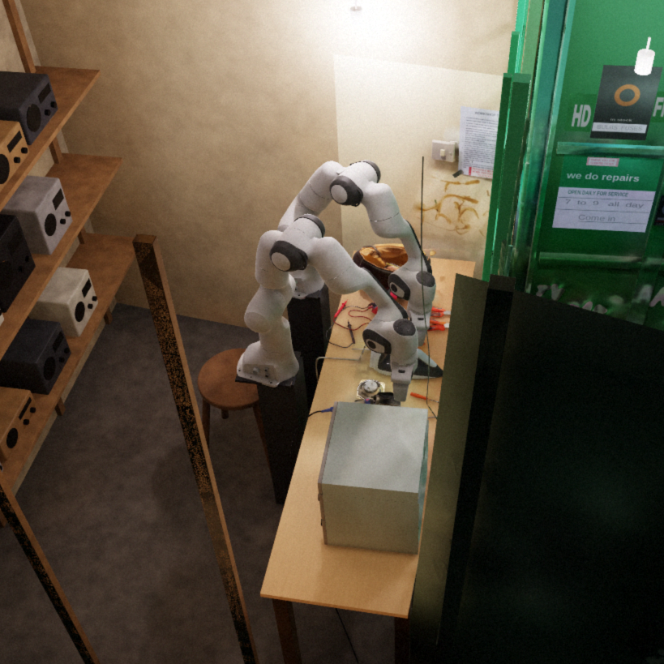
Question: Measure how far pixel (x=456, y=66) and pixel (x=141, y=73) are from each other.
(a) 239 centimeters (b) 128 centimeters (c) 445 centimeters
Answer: (b) 128 centimeters

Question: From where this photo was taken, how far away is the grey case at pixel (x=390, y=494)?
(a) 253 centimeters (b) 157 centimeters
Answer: (a) 253 centimeters

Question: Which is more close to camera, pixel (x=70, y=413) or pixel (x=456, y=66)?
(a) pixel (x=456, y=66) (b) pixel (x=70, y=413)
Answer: (a) pixel (x=456, y=66)

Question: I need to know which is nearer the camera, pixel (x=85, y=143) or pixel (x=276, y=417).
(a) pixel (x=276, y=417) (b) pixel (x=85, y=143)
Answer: (a) pixel (x=276, y=417)

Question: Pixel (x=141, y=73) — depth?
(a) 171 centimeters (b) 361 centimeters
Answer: (b) 361 centimeters

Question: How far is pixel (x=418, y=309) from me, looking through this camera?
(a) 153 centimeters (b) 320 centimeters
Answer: (b) 320 centimeters

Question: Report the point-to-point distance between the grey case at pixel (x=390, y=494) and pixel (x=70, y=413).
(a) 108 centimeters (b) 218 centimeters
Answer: (b) 218 centimeters

